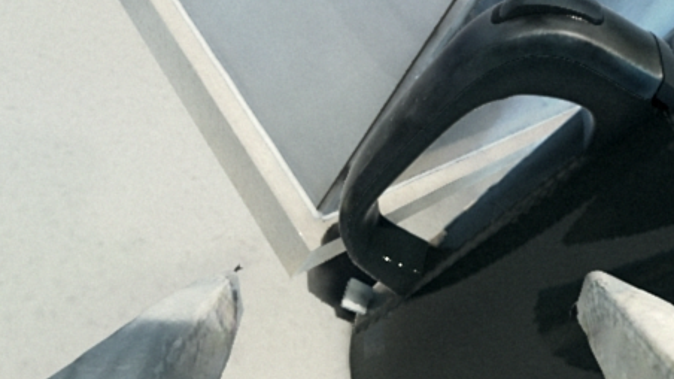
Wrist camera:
left or right of the gripper, point x=363, y=373? Tell me briefly. -> Left, I think.
After going 4 in forward, am I still short of point x=363, y=373? True or false? -> true
